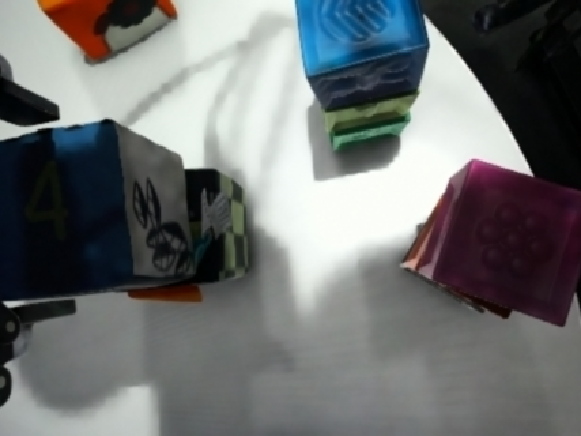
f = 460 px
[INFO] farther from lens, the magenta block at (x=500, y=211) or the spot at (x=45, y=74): The spot at (x=45, y=74)
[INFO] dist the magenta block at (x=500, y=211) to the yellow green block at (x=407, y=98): 4.2 inches
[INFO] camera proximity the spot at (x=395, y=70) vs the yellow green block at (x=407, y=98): The spot at (x=395, y=70)
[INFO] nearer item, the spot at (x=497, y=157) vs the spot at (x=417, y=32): The spot at (x=417, y=32)
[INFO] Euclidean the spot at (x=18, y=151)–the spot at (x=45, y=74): 8.8 inches
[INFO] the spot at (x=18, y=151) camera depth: 8.8 inches
